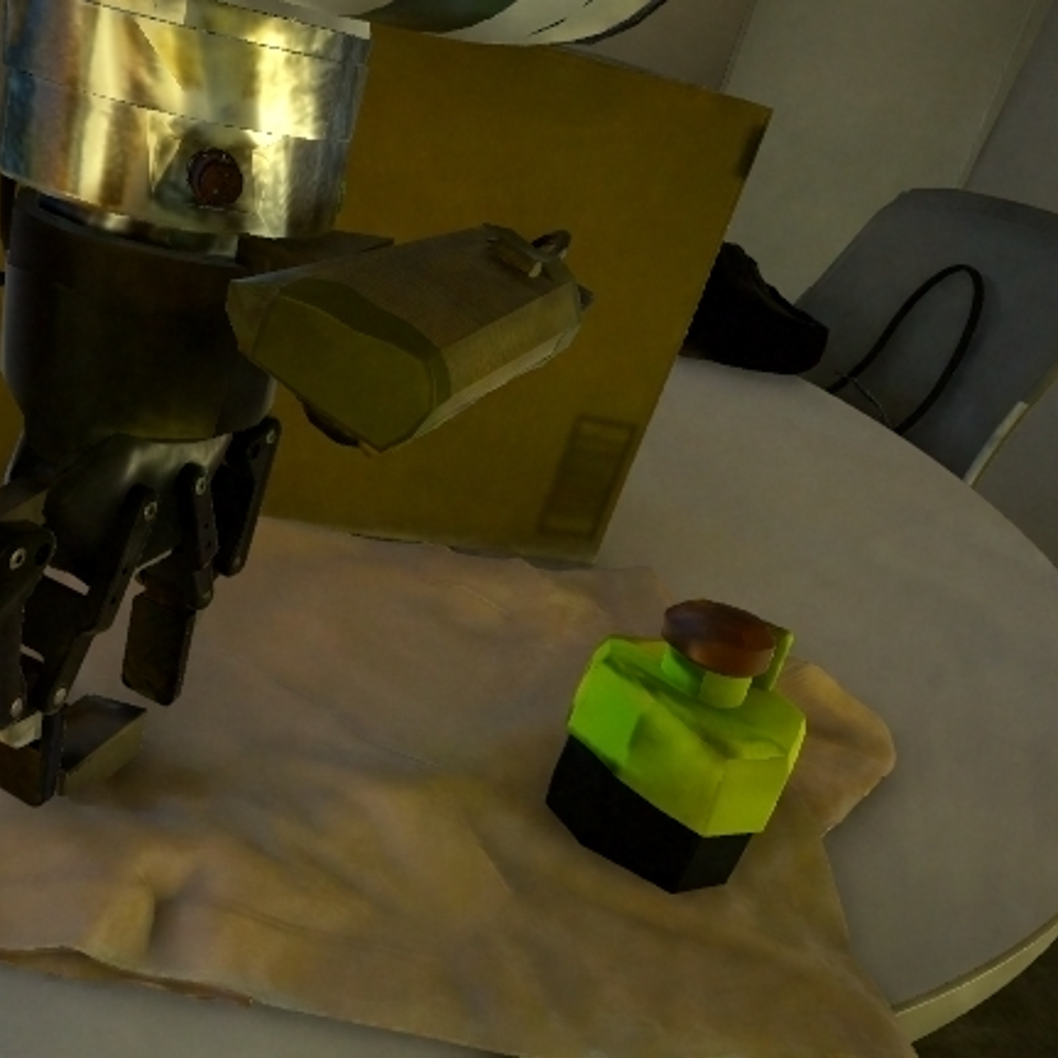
Q: How much jaw opening does the yellow-green faceted block require?
A. 7.9 cm
B. 3.4 cm
C. 5.2 cm
A: A
Q: The yellow-green faceted block — depth?
A. 35.2 cm
B. 49.8 cm
A: A
